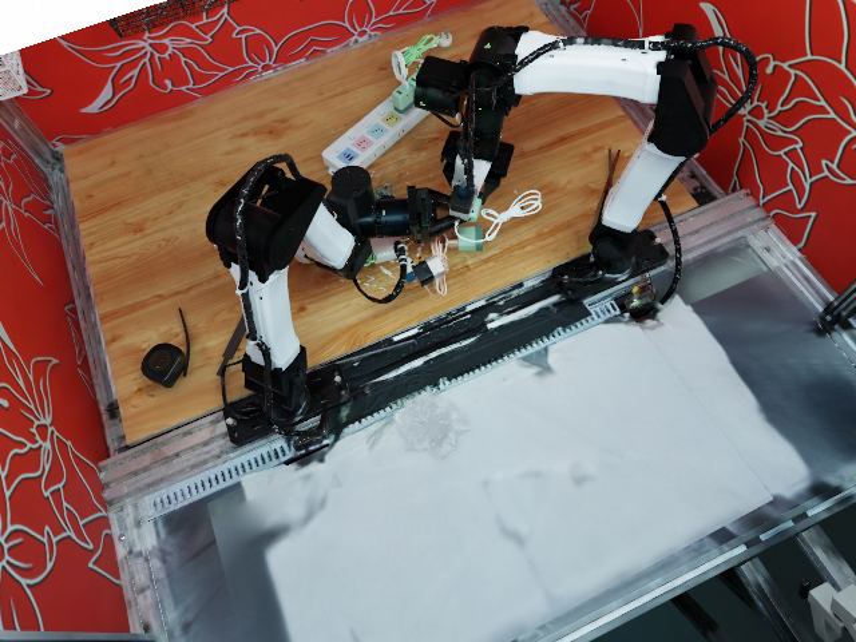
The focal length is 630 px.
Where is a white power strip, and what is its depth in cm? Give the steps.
Location: (396, 126)
Edges: (361, 120), (386, 150)
Size in the image = sqrt((386 - 361)**2 + (150 - 120)**2) = 39 px
True size ~ 8.3 cm
Distance = focal length * true size / size in the image = 630 * 8.3 / 39 = 134.1 cm
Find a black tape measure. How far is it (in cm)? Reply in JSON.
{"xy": [158, 367], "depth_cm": 105.9}
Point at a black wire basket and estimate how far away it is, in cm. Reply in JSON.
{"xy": [111, 22], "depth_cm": 103.1}
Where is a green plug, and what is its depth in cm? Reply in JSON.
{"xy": [475, 213], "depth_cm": 100.6}
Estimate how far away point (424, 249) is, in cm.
117.6
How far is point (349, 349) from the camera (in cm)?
109.0
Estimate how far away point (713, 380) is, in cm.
103.2
